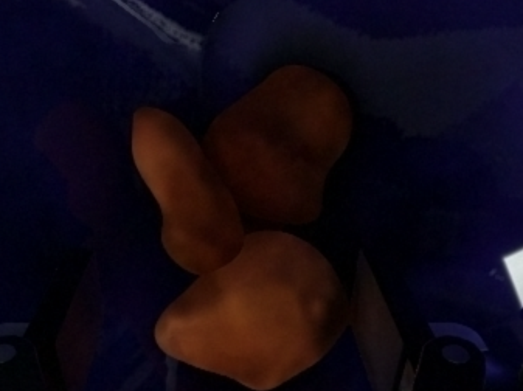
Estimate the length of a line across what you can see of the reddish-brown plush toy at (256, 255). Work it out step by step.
Real size: about 7.1 cm
Edge pixels: (238, 100), (273, 387)
Size in the image = sqrt((273 - 238)^2 + (387 - 100)^2) = 289 px
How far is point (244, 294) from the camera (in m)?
0.11
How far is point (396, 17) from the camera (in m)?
0.12
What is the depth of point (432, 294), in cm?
13.9
